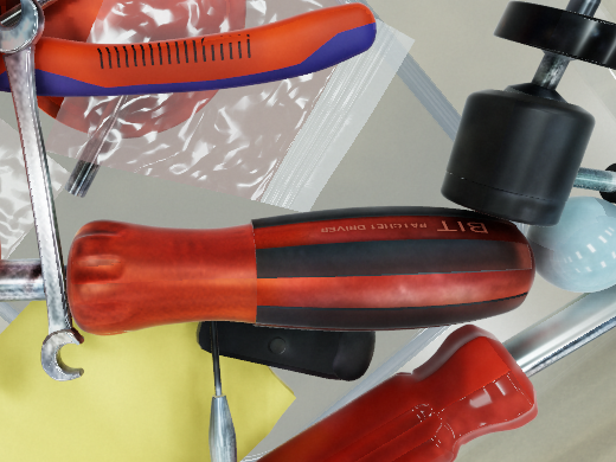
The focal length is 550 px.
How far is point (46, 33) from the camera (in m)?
0.14
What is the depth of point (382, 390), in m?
0.15
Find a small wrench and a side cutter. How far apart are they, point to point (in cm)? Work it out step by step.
Small wrench: pixel (33, 149), depth ≈ 12.0 cm
Side cutter: pixel (307, 43), depth ≈ 11.1 cm
Gap in the image plane ≈ 6.2 cm
Depth gap = 12.0 - 11.1 = 0.9 cm
Total distance = √(gap in the image plane² + depth gap²) = √(6.2² + 0.9²) = 6.3 cm
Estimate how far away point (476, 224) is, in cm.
13.1
